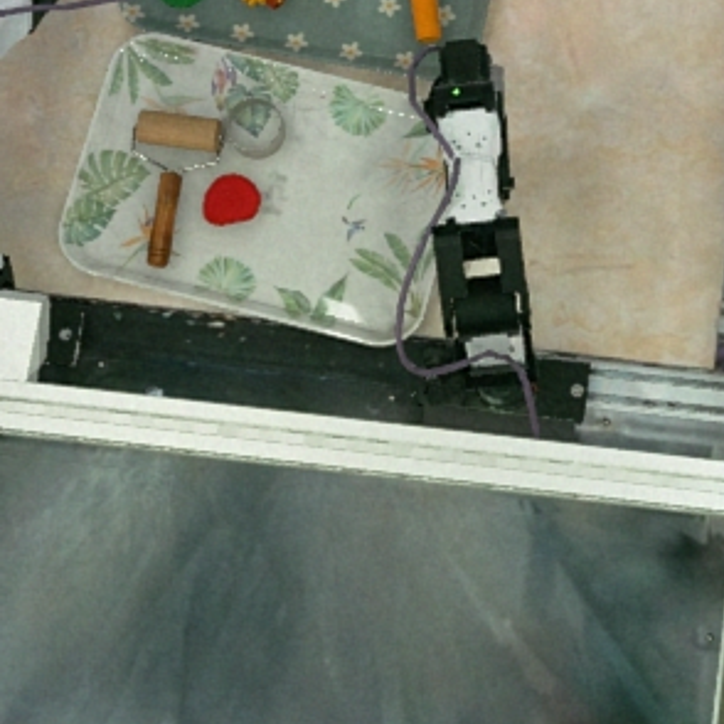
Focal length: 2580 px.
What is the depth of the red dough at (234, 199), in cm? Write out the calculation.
Actual span: about 6.7 cm
Opposite edges: (205, 199), (260, 199)
Span in pixels = 260 - 205 = 55 px
Depth = focal length * actual span / span in pixels = 2580 * 6.7 / 55 = 314.3 cm
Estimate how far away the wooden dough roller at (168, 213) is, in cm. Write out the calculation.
Actual span: about 18.9 cm
Opposite edges: (161, 268), (181, 113)
Span in pixels = sqrt((181 - 161)^2 + (268 - 113)^2) = 156 px
Depth = focal length * actual span / span in pixels = 2580 * 18.9 / 156 = 312.6 cm
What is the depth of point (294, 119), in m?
3.149
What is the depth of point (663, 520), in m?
3.040
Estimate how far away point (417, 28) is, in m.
3.146
